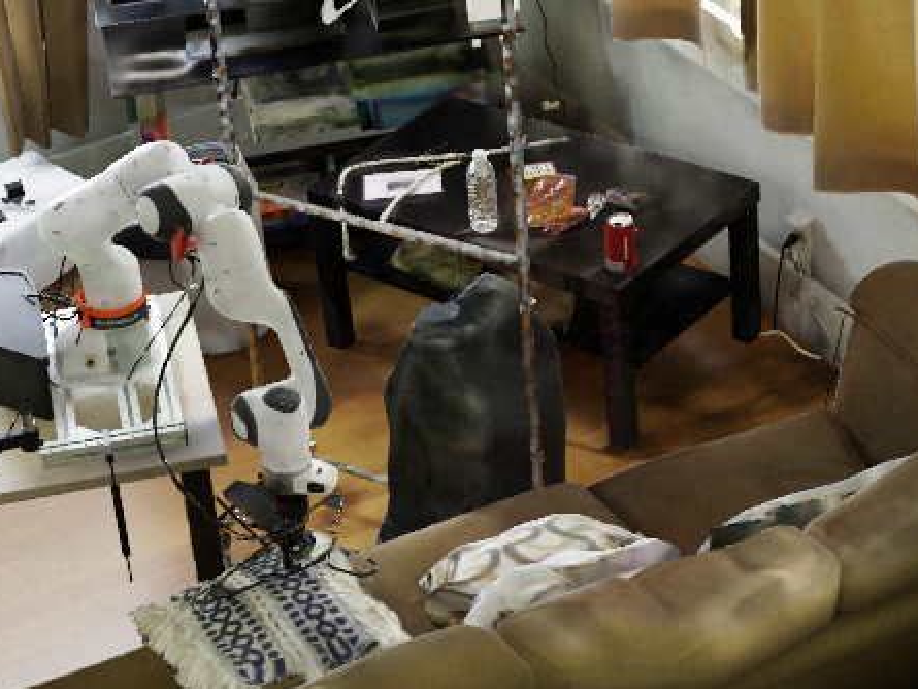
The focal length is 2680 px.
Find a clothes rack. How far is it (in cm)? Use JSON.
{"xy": [512, 116], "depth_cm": 500.1}
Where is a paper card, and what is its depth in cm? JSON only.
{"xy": [378, 186], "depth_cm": 632.9}
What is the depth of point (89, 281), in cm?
503.1
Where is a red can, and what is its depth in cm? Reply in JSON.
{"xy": [619, 250], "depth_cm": 586.7}
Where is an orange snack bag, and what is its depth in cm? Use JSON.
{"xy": [560, 190], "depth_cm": 606.3}
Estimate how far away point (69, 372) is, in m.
5.118
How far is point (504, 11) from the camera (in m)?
4.885
